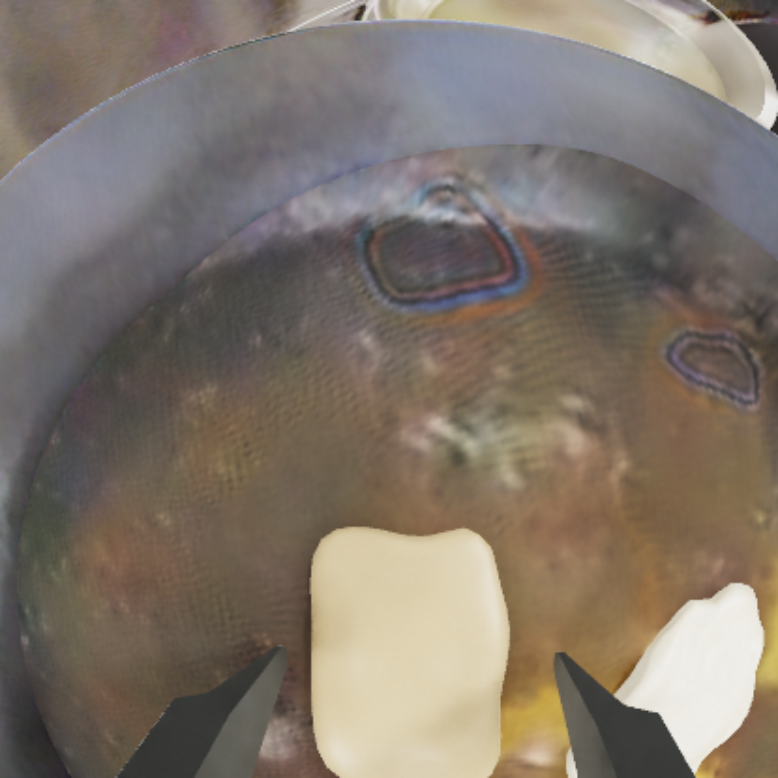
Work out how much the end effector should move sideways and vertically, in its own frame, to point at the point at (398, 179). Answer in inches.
Shift 0.3 inches left and 5.2 inches up.
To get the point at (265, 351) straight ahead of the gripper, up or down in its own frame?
Shift up.
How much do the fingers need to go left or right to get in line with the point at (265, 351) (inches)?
1.8 inches left, roughly.
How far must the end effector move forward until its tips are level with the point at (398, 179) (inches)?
Approx. 2.0 inches.
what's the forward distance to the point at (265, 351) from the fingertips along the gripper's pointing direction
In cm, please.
The point at (265, 351) is 3.5 centimeters ahead.
